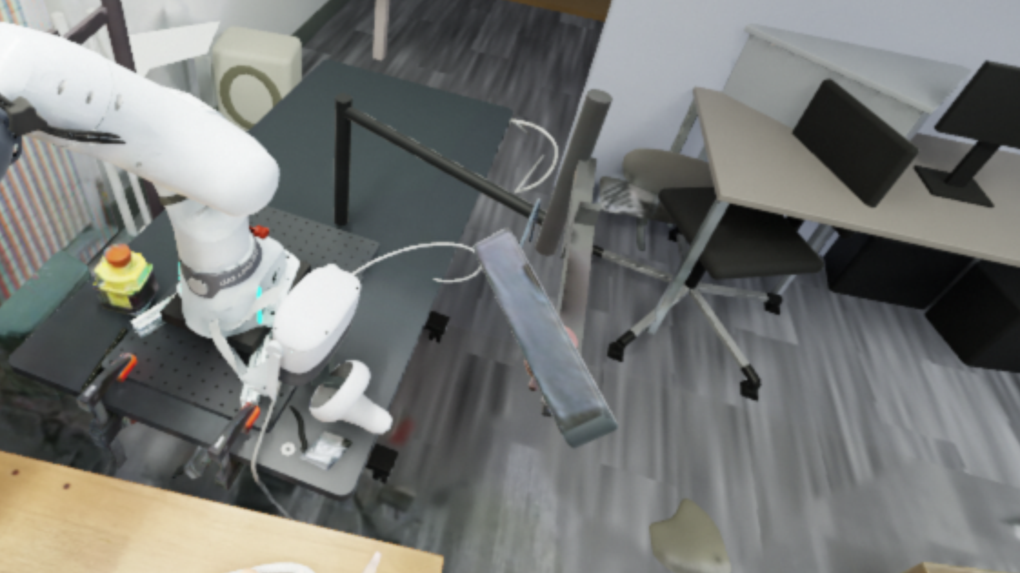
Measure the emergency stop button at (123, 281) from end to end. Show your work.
Physical size: about 11.4 cm
Edges: (108, 310), (139, 254)
Size in the image = sqrt((139 - 108)^2 + (310 - 254)^2) = 64 px
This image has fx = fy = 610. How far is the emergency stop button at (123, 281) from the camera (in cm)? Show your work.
Distance = focal length * physical size / size in the image = 610 * 11.4 / 64 = 108.7 cm
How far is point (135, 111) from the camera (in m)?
0.679
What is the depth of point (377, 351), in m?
1.103
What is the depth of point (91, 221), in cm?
219.7
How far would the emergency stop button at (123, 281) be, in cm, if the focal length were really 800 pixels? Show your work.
Distance = focal length * physical size / size in the image = 800 * 11.4 / 64 = 142.5 cm
